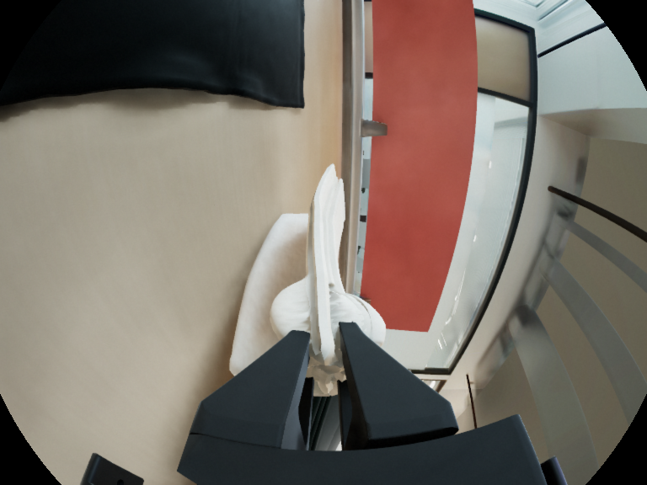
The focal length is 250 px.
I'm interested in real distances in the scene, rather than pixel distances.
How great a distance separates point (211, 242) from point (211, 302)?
1.60 inches

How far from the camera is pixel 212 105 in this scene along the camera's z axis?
0.125 meters

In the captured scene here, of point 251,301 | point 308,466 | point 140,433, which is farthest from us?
point 251,301

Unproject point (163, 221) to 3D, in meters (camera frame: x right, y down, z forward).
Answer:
(-0.080, -0.011, 0.105)

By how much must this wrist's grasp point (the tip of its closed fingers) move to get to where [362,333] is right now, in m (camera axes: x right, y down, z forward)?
(0.012, -0.003, -0.037)

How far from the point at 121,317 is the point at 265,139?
0.591 feet

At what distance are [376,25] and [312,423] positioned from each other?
0.840 m

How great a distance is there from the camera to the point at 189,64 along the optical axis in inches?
3.51

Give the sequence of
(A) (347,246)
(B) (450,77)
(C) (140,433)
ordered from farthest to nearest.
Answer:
1. (A) (347,246)
2. (B) (450,77)
3. (C) (140,433)

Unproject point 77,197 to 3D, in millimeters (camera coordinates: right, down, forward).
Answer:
(-89, -16, 56)

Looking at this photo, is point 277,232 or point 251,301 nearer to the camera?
point 251,301

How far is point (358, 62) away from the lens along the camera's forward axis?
0.532m

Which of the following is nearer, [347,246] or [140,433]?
[140,433]

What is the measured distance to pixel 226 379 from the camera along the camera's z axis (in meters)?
0.168

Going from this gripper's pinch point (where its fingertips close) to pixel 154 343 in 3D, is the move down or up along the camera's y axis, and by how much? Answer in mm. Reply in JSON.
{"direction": "down", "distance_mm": 18}

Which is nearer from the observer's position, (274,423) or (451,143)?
(274,423)

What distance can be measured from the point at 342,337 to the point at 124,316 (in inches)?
3.74

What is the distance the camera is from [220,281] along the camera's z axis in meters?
0.161

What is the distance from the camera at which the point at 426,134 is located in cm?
60.8

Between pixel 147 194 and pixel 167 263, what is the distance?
38 millimetres

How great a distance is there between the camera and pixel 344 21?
18.64 inches

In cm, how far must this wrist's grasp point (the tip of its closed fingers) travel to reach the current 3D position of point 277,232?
13.0

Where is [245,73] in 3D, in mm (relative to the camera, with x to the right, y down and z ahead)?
(-56, -122, 142)

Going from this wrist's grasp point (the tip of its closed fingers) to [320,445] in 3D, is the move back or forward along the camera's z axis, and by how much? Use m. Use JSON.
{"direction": "forward", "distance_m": 0.052}

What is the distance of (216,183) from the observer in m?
0.145

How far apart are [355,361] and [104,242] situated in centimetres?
10.1

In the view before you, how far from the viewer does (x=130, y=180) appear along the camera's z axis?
0.080 metres
